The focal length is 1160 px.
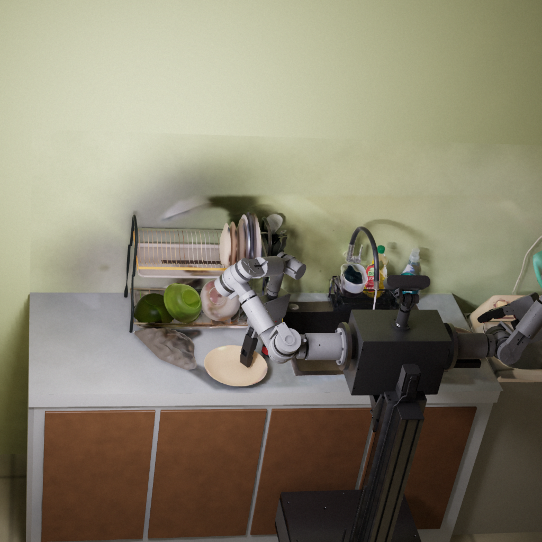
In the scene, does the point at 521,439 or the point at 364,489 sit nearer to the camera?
the point at 364,489

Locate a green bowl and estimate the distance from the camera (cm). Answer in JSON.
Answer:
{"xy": [184, 296], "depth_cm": 455.9}

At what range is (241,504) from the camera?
4.748 m

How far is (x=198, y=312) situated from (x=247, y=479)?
707 mm

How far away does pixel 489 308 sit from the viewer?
4942mm

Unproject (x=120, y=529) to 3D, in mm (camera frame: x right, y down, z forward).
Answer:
(-612, 1051, 4719)

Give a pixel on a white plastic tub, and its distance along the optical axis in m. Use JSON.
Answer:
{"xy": [354, 291], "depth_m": 4.820}

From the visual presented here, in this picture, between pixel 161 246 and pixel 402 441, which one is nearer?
pixel 402 441

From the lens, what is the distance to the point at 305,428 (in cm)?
455.8

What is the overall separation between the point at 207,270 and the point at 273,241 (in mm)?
347

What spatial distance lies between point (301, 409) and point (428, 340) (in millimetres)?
744

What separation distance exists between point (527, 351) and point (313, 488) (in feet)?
3.678

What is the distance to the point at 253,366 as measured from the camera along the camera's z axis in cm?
450.2

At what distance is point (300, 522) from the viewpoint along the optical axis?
4536mm

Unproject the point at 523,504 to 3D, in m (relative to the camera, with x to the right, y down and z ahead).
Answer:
(1.112, 1.028, 5.116)

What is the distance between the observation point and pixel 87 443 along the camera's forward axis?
14.497 feet

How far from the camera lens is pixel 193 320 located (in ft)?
15.183

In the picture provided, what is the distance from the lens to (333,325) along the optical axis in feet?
16.145
